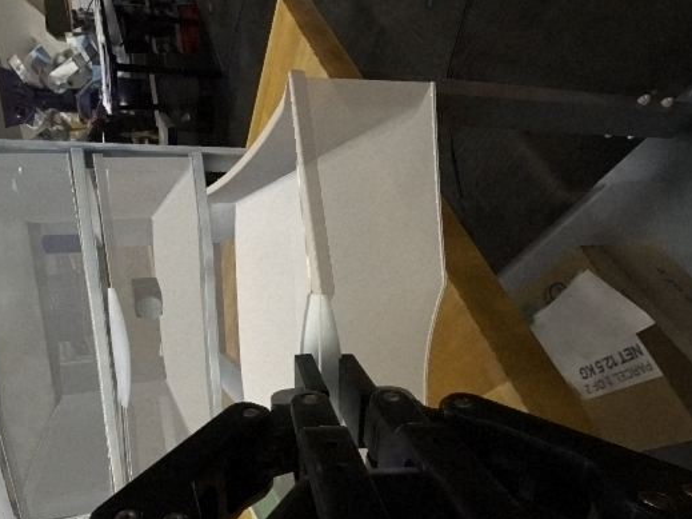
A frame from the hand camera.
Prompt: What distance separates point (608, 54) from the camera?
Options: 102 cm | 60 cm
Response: 102 cm

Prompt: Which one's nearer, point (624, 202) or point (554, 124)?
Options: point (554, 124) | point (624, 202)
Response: point (554, 124)

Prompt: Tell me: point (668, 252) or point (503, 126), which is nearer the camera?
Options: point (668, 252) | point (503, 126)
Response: point (503, 126)

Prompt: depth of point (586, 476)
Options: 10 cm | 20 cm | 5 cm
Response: 10 cm

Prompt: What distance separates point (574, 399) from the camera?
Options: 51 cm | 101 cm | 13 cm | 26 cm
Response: 26 cm

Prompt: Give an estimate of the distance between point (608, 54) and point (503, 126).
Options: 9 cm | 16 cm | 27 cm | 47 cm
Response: 47 cm

